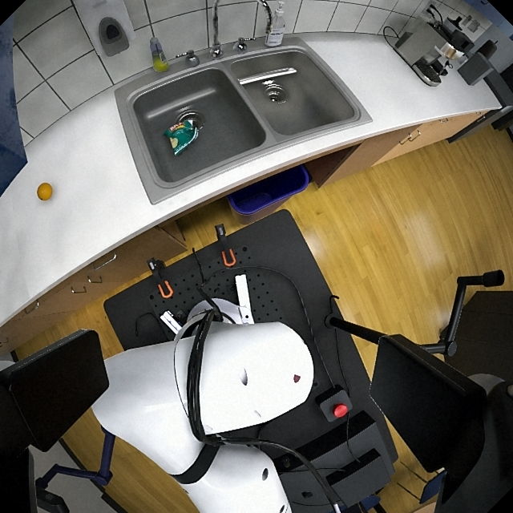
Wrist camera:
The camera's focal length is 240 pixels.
- Going 29 cm along the direction the fingers point: short of point x=106, y=438 still?
- No.
- If the gripper were to line up with point x=106, y=438, would it shift left or right?
- Left.
- From the fingertips, how far forward (along the gripper axis) is point x=191, y=379? No need to be exact.
- 10 cm.
- how much do we translate the arm in the plane normal to the approach direction to target point x=191, y=379
No need to be exact.
- Left by 5 cm, down by 8 cm.
- depth from camera for point x=187, y=357
No need to be exact.
- 20 cm.
- Point x=187, y=357 — how much sideways and how much up or down to line up? No need to be exact.
- Left by 6 cm, down by 7 cm.
